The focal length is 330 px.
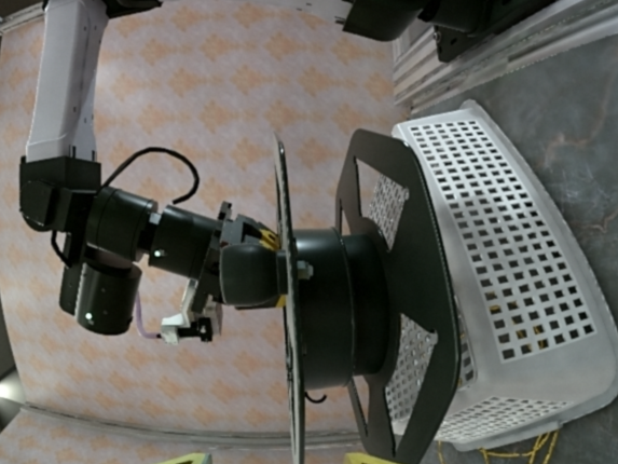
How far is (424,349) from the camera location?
252 mm

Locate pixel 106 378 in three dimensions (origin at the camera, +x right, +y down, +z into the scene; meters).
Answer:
(-0.461, 0.337, 0.599)

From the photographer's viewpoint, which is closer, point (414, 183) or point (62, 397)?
point (414, 183)

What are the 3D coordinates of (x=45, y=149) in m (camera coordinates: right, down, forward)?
(-0.222, -0.074, 0.210)

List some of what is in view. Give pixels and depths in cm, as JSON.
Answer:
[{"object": "white plastic basket", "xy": [529, 377], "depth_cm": 15.6}, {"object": "black cable reel", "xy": [353, 308], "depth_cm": 18.8}]

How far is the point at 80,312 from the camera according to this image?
23.2 cm

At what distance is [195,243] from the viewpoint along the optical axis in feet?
0.813

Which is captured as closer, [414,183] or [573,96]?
[414,183]

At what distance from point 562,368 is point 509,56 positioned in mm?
299

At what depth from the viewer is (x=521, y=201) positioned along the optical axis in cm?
24.0

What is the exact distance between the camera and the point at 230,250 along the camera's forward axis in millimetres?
135

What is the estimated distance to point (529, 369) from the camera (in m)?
0.159

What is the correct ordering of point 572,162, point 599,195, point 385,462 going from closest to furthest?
point 385,462 < point 599,195 < point 572,162

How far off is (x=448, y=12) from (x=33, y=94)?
79.4 cm

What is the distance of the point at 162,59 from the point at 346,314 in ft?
1.981

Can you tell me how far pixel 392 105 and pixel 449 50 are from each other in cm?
25.9

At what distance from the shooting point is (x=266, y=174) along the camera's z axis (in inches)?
22.91

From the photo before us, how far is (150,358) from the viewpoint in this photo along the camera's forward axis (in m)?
0.599
